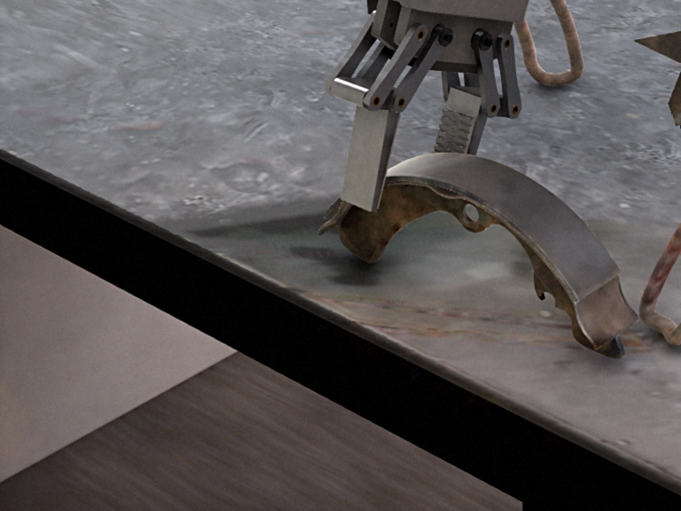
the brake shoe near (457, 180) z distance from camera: 41 inches
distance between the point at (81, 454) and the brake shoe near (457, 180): 37 inches
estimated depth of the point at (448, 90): 44 inches
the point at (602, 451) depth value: 38 inches
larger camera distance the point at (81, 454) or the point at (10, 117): the point at (81, 454)
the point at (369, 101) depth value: 40 inches
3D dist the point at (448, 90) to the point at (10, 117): 14 inches
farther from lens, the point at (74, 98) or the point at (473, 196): the point at (74, 98)
